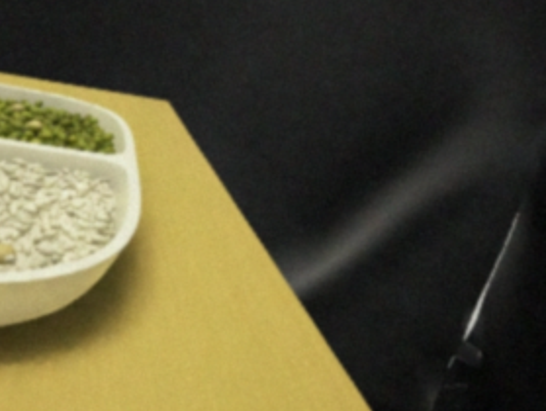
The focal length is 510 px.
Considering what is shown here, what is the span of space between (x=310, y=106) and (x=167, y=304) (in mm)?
313

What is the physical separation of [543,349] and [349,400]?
54.9 centimetres

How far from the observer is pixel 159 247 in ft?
0.500

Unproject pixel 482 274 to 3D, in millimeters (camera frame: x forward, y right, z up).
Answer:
(644, 226, -73)

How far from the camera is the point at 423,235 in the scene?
637mm

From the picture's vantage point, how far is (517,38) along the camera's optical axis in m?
0.514

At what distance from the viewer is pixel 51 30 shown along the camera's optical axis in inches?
17.12

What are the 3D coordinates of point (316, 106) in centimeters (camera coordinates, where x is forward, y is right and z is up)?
(41.6, 3.1, 8.1)

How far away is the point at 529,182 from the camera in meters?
0.617

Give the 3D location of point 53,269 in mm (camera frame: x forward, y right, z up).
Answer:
(90, -41, -12)

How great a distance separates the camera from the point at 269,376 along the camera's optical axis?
11.4 centimetres

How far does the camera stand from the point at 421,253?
65.3 cm

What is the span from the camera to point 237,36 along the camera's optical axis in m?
0.429

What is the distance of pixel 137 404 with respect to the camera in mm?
95
